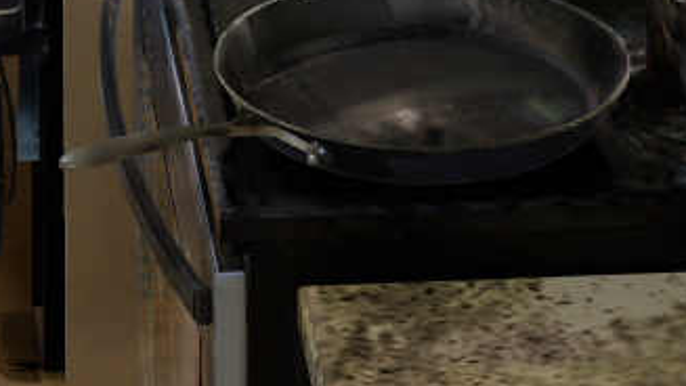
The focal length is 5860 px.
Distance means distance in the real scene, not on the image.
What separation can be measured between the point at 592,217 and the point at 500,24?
0.878 feet

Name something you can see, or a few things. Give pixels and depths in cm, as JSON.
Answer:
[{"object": "black frying pan", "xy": [540, 82], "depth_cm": 450.4}]

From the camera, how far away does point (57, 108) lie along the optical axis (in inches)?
237.80

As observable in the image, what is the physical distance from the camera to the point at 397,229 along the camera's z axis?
4.34 meters

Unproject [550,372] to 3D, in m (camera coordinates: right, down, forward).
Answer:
(0.149, 0.129, 4.218)

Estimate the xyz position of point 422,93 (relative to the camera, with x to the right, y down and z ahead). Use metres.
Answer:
(0.061, -0.076, 4.485)

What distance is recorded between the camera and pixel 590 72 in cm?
449.8

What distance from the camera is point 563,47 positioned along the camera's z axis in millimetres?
4532

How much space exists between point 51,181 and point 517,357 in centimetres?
189.2

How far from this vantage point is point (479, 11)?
457.4 centimetres

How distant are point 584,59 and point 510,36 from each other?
7.8cm

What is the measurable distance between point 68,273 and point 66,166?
189.6cm

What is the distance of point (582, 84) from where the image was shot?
14.751ft

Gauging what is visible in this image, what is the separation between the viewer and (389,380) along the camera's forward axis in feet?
13.79

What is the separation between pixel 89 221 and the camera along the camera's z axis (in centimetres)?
606.8
